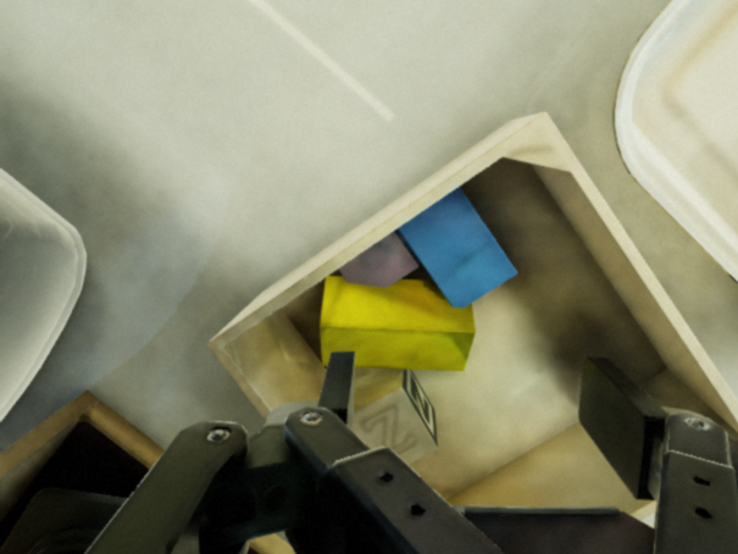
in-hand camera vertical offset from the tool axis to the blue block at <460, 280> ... 2.1 cm up
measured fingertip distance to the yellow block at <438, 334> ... 3.3 cm
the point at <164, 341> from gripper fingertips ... 14.8 cm
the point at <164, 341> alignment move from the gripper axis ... 12.7 cm left / 1.7 cm down
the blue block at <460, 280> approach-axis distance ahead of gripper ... 4.1 cm
